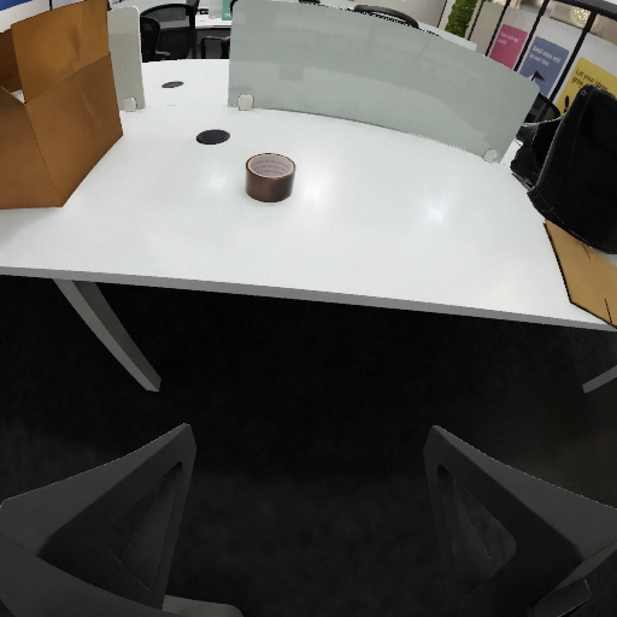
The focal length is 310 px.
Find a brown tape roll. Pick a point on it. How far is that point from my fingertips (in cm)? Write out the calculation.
Where the fingertips would meet: at (309, 443), depth ~ 10.7 cm
Brown tape roll: at (274, 184), depth ~ 47.4 cm
Ahead = object depth - fingertip depth = 47.4 - 10.7 = 36.7 cm
Right of the fingertips ~ -5.5 cm
Down from the fingertips ~ -24.7 cm
Straight-line distance = sqrt(ahead**2 + right**2 + down**2) = sqrt(36.7**2 + (-5.5)**2 + (-24.7)**2) = 44.6 cm
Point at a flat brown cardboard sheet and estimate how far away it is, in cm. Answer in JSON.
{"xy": [583, 281], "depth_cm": 55.2}
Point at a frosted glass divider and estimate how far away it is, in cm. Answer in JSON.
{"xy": [330, 56], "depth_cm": 58.6}
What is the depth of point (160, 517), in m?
0.081
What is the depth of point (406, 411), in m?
1.110
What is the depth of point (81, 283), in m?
0.495
